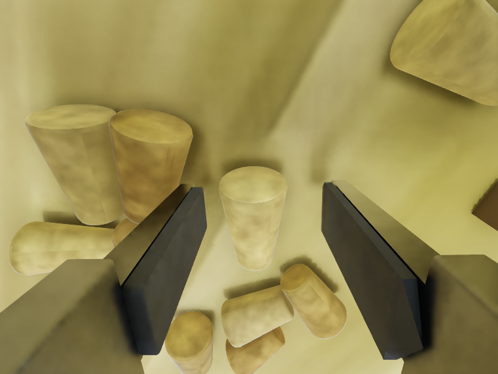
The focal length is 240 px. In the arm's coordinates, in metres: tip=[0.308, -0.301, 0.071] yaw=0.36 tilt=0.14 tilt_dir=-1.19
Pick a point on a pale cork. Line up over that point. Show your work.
Pale cork: at (251, 319)
Where the gripper would land: (261, 178)
Error right in the picture ≈ -0.005 m
Error up in the picture ≈ -0.062 m
Picture right, in the arm's axes = (cos(yaw), sin(yaw)) = (cos(0.36), sin(0.36)) = (0.936, 0.352)
Picture up, in the arm's axes = (-sin(yaw), cos(yaw)) = (-0.352, 0.936)
Move = error right × picture right + error up × picture up = -0.005 × (0.936, 0.352) + (-0.062) × (-0.352, 0.936) = (0.017, -0.060) m
Goal = tip + move = (0.308, -0.301) + (0.017, -0.060) = (0.325, -0.361) m
Length of the move = √(0.017² + (-0.060)²) = 0.062 m
Lined up to begin with (within 0.02 m)? 0.062 ≥ 0.02, so no
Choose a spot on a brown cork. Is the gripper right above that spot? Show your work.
Brown cork: at (300, 293)
Where the gripper would land: (261, 178)
Error right in the picture ≈ 0.015 m
Error up in the picture ≈ -0.046 m
Picture right, in the arm's axes = (cos(yaw), sin(yaw)) = (cos(0.36), sin(0.36)) = (0.936, 0.352)
Picture up, in the arm's axes = (-sin(yaw), cos(yaw)) = (-0.352, 0.936)
Move = error right × picture right + error up × picture up = 0.015 × (0.936, 0.352) + (-0.046) × (-0.352, 0.936) = (0.030, -0.038) m
Goal = tip + move = (0.308, -0.301) + (0.030, -0.038) = (0.338, -0.339) m
Length of the move = √(0.030² + (-0.038)²) = 0.048 m
Lined up (within 0.02 m)? 0.048 ≥ 0.02, so no
